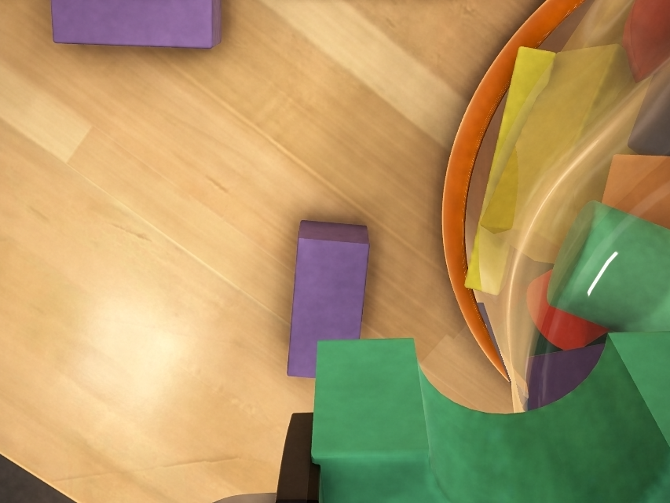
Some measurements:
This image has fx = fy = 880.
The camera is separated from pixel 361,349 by 164 mm.
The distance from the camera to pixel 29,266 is 483 mm.
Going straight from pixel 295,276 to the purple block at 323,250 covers 20 mm.
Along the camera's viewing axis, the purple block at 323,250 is 444 mm out.
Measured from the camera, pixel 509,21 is 443 mm away.
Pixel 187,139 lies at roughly 461 mm from the camera.
